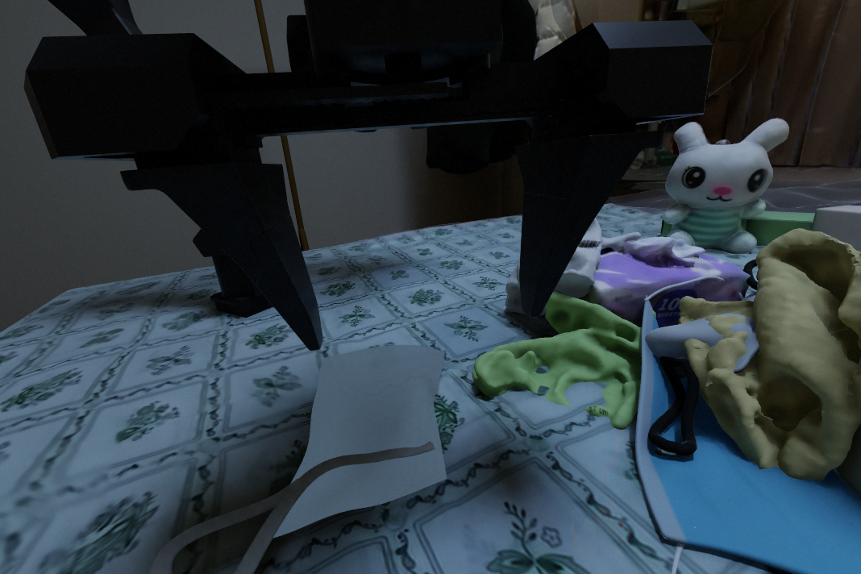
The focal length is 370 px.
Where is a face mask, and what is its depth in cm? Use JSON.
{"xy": [671, 344], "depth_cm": 23.8}
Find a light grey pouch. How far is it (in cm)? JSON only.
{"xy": [363, 430], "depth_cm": 21.6}
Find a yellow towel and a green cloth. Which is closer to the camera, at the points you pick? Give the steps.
Yellow towel: pixel (810, 418), depth ~ 17.8 cm
Green cloth: pixel (587, 334), depth ~ 27.9 cm
Compare the depths: 17.8 < 27.9
Closer to the camera: yellow towel
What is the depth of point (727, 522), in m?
0.156
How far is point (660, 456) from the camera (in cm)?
19.1
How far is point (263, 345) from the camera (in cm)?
35.5
